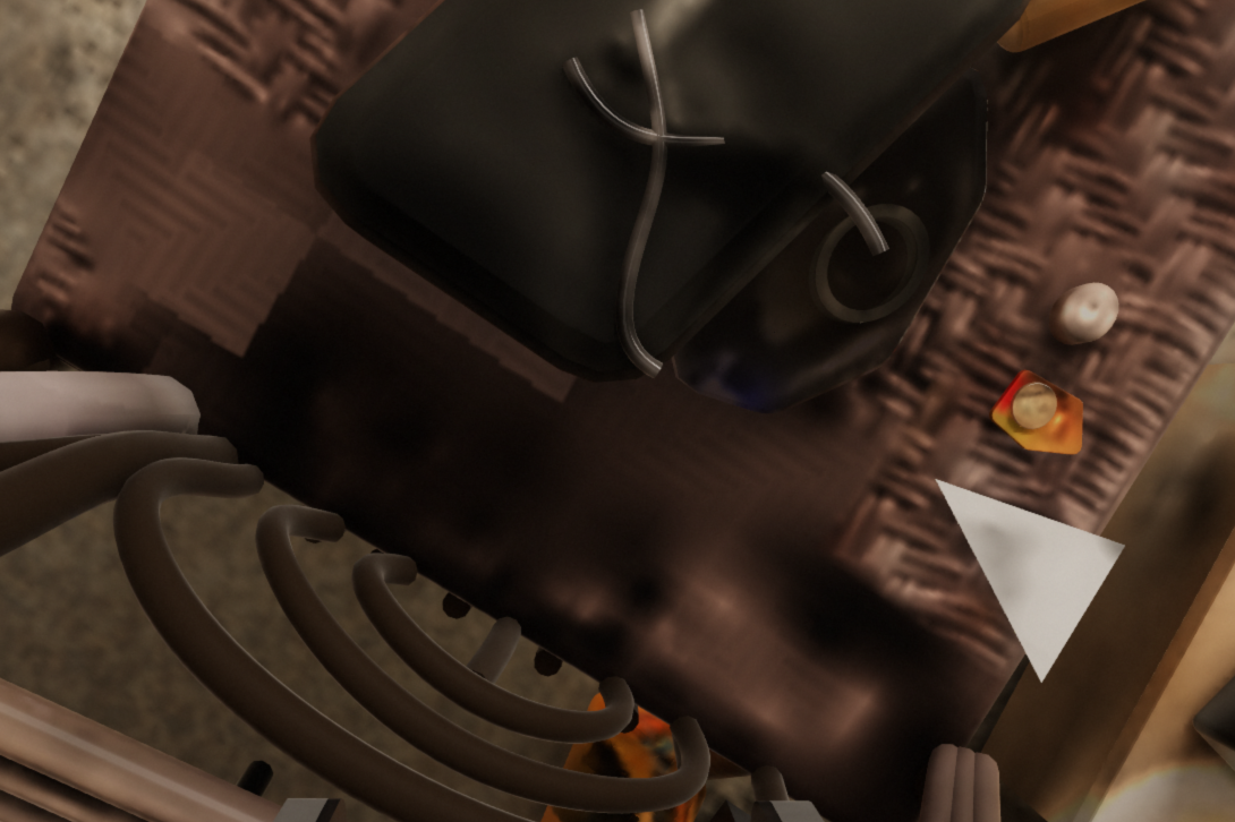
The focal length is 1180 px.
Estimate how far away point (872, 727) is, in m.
0.541
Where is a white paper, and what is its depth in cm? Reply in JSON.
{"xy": [1049, 585], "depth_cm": 52.2}
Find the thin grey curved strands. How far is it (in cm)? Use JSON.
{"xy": [575, 76], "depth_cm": 41.9}
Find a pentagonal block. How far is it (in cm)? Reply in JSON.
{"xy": [1036, 408], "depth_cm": 50.8}
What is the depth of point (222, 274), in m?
0.516
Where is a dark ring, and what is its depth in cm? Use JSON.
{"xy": [911, 227], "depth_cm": 46.7}
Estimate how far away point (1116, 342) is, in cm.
51.1
